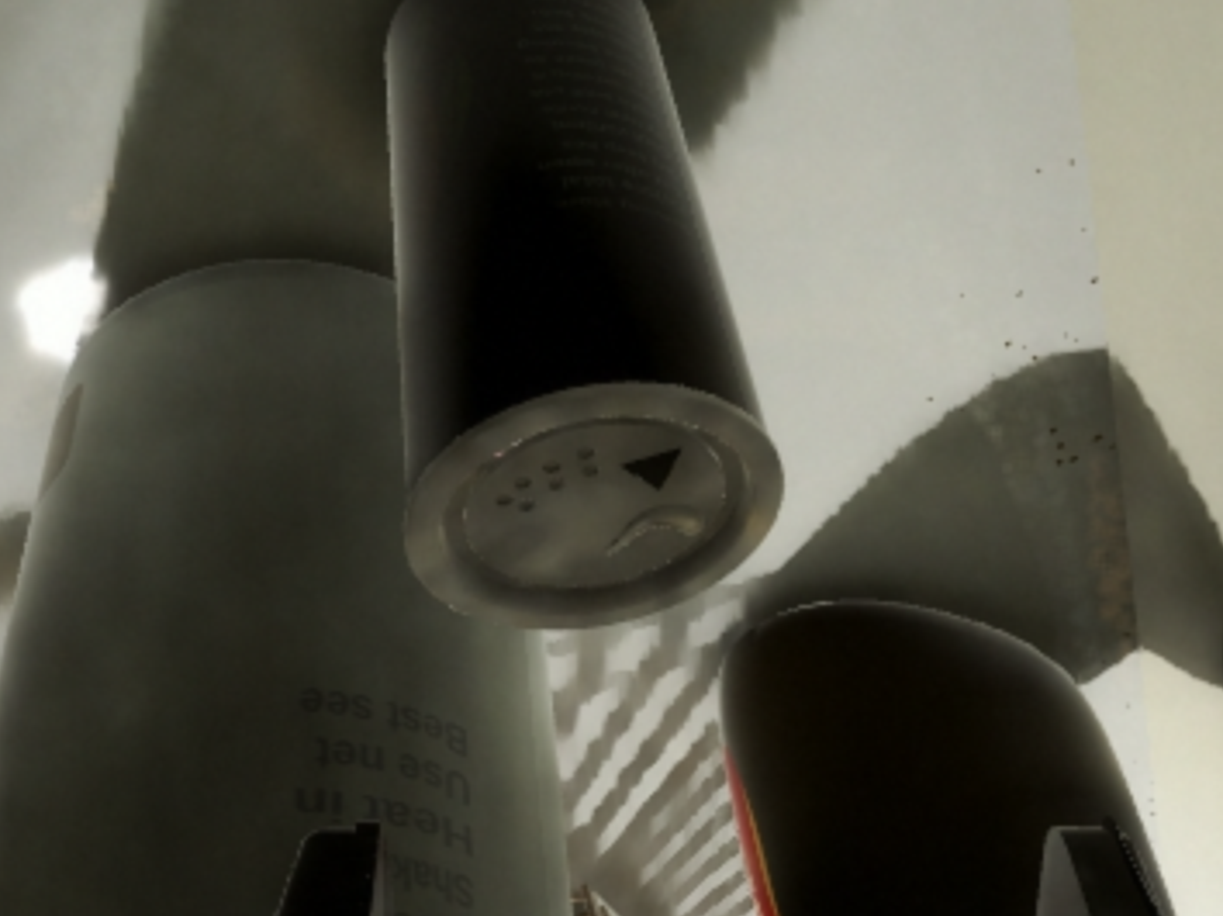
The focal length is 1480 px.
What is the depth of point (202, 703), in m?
0.182
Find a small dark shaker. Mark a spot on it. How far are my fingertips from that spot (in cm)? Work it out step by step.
Where the fingertips would meet: pixel (713, 877), depth ≈ 13.0 cm
Small dark shaker: pixel (526, 298), depth ≈ 15.9 cm
Ahead = object depth - fingertip depth = 15.9 - 13.0 = 2.9 cm
Right of the fingertips ≈ -1.9 cm
Down from the fingertips ≈ -5.0 cm
Total distance = sqrt(ahead^2 + right^2 + down^2) = sqrt(2.9^2 + (-1.9)^2 + (-5.0)^2) = 6.1 cm
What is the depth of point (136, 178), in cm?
23.3
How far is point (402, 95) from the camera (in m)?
0.202
